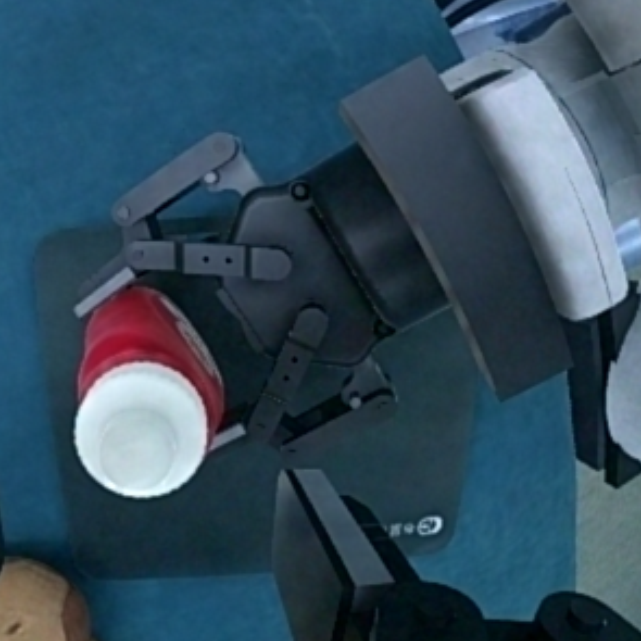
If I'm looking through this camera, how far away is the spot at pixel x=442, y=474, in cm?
approximately 35 cm

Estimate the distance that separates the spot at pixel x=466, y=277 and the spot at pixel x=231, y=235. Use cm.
approximately 10 cm

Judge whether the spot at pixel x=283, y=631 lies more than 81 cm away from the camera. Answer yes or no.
no

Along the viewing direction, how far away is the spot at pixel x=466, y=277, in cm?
approximately 13 cm

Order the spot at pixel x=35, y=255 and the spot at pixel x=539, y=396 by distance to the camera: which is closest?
the spot at pixel x=35, y=255

